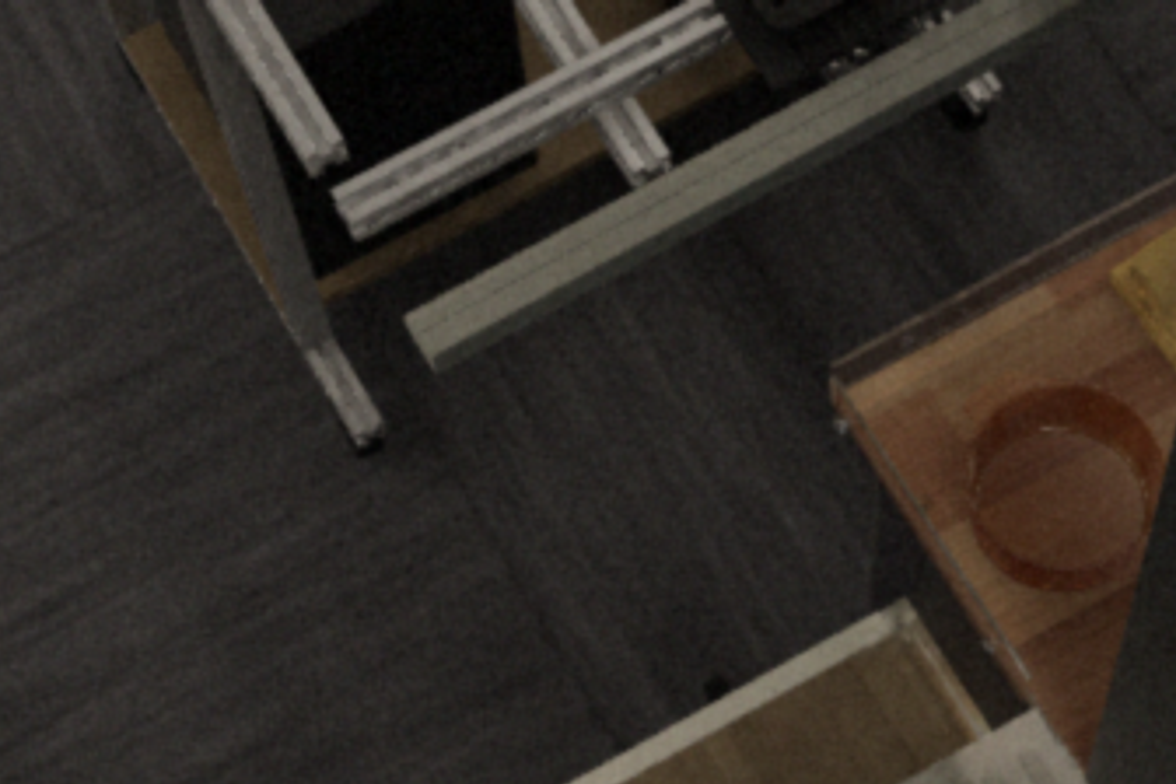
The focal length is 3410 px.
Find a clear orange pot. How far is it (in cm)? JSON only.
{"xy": [1076, 470], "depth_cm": 147.7}
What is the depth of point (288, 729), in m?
2.09
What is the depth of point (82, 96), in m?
2.23
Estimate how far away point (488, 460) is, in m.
2.14
